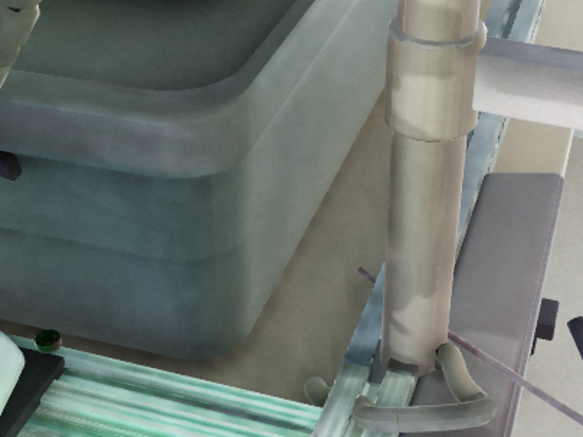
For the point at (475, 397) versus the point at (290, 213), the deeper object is the point at (290, 213).
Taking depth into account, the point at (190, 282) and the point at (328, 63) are 16 cm apart.
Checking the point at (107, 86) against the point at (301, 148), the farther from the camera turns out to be the point at (301, 148).
